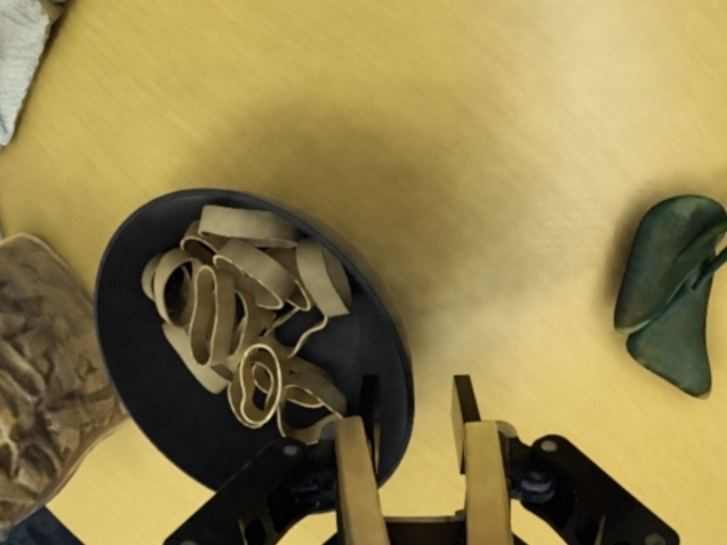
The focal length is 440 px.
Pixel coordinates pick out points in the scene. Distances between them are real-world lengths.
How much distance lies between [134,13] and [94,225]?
147 millimetres

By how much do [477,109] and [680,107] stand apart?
10.2 cm

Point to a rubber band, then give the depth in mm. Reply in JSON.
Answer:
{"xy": [225, 319], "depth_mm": 211}

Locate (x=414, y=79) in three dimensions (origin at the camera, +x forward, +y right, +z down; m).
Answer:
(0.194, 0.023, -0.091)

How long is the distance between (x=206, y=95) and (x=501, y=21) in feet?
0.526

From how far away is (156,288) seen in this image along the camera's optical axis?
0.689 ft

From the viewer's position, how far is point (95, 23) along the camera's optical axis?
22.9cm

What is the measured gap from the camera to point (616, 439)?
22.1cm

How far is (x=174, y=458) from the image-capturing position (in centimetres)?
22.4

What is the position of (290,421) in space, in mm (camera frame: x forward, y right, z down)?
(260, -46, 91)

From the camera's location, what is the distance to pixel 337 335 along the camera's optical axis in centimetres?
24.1

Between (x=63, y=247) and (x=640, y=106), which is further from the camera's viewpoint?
(x=63, y=247)

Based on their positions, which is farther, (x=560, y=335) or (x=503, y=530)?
(x=560, y=335)

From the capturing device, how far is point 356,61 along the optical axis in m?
0.198

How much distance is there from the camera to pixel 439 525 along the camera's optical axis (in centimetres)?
10.2

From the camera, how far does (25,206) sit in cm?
29.4

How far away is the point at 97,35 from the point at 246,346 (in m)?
0.230

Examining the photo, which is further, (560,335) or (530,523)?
(530,523)
